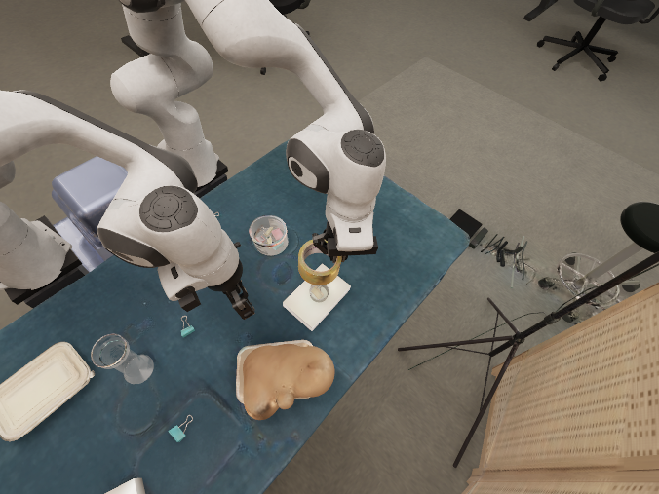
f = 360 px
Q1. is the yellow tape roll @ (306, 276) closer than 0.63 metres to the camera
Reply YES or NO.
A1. NO

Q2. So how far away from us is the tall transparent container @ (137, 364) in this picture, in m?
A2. approx. 0.768 metres

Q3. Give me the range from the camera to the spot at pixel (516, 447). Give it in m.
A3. approx. 1.234 metres

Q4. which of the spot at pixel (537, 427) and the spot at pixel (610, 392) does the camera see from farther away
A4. the spot at pixel (537, 427)

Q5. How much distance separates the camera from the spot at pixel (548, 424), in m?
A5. approx. 1.121 metres

